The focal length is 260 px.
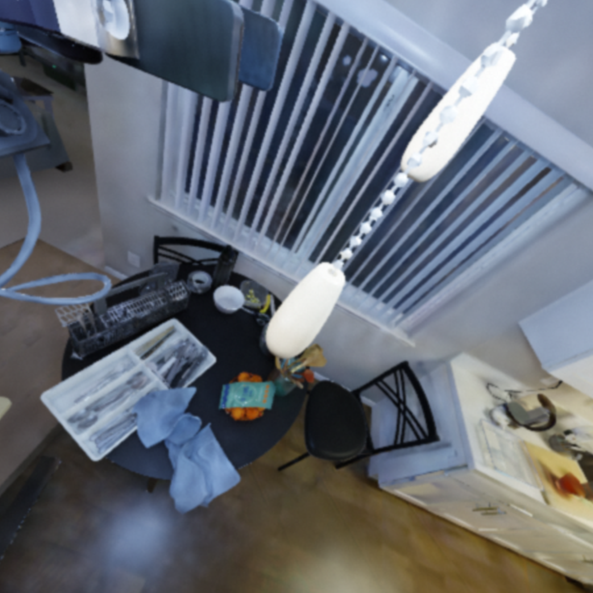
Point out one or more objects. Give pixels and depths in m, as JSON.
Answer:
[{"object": "light blue towel", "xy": [206, 465], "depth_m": 0.942}, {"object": "chair", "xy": [348, 424], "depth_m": 1.582}, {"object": "grey dishwasher cutlery basket", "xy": [129, 320], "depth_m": 1.028}, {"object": "white cutlery tray", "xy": [65, 403], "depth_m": 0.891}]

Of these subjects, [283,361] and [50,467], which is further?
[50,467]

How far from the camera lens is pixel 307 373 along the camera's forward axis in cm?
114.0

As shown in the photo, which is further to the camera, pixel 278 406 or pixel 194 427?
pixel 278 406

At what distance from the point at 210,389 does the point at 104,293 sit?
1.026 metres

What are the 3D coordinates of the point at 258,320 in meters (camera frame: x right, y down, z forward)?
(-0.206, 0.133, 1.452)

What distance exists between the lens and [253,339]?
136.5cm

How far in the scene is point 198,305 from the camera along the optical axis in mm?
1355

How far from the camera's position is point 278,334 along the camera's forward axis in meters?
0.085

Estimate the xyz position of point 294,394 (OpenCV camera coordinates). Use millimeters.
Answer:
(-5, 476, 1265)

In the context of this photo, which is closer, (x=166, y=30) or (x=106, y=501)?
(x=166, y=30)

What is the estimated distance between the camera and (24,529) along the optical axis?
3.782 ft

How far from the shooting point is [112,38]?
0.206 ft

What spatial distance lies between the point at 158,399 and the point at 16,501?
930 millimetres

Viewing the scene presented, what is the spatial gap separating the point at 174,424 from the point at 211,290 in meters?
0.718

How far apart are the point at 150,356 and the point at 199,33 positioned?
1.183m

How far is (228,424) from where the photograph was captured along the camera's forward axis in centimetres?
106.2

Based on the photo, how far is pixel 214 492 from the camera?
2.982 ft
